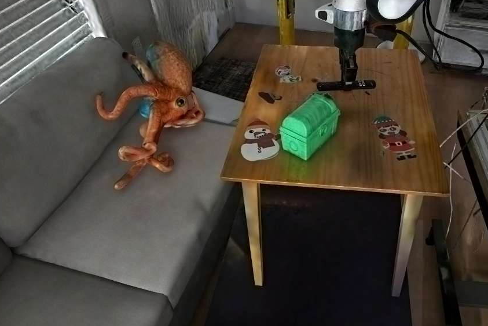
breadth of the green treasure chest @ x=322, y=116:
0.16 m
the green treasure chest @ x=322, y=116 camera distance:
0.92 m
